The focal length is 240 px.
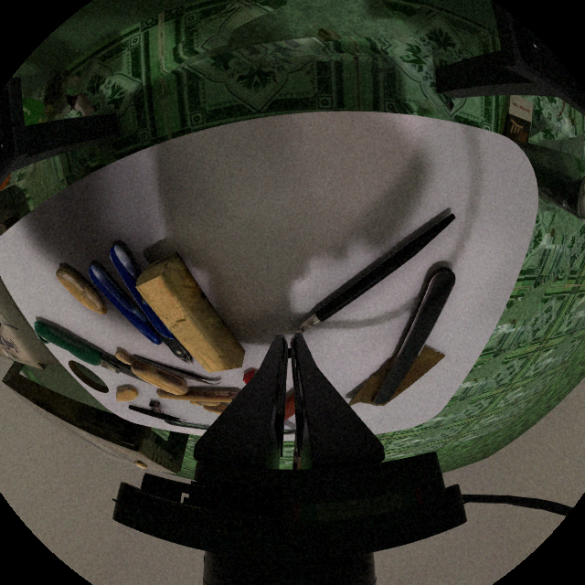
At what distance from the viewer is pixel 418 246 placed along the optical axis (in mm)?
125

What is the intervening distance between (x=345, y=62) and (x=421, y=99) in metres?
0.13

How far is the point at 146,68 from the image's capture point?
0.22 metres

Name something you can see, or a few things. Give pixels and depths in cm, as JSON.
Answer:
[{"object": "black craft knife", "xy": [411, 250], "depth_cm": 12.7}, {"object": "blue handled cutting pliers", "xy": [161, 333], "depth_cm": 17.4}, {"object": "wooden block", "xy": [200, 336], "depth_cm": 15.0}, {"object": "green utility knife", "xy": [98, 358], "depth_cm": 20.6}, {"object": "dark grey nail file", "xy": [427, 322], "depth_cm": 16.1}]

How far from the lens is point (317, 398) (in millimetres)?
77

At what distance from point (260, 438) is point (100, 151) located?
0.51 metres

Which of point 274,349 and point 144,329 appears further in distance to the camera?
point 144,329

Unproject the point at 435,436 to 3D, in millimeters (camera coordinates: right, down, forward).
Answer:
(797, 802, 1031)

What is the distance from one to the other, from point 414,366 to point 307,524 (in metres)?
0.20

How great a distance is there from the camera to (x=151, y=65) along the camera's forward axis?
0.22 metres

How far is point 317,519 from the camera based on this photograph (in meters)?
0.04

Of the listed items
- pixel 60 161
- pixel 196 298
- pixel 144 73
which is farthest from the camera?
pixel 60 161

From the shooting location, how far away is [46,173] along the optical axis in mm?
297

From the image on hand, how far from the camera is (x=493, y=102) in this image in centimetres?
22.1

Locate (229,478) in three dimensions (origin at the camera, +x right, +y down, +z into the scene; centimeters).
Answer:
(-1.6, 4.8, 4.8)

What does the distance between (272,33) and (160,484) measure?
0.46 metres

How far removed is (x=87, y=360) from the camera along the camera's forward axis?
0.21 meters

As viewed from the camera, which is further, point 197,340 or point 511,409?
point 511,409
